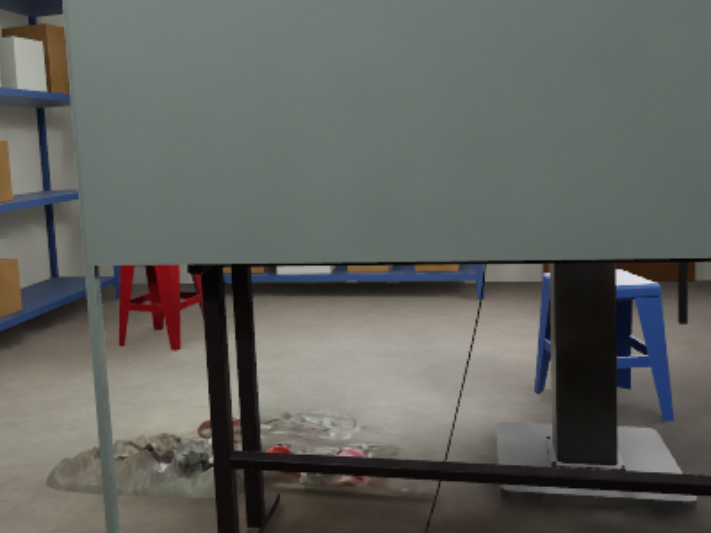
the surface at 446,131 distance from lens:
1.30 m.
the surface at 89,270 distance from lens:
1.45 m.
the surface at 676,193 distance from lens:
1.26 m.
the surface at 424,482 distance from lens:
2.18 m.
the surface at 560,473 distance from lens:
1.54 m.
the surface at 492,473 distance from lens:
1.55 m.
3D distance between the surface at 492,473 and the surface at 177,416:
1.52 m.
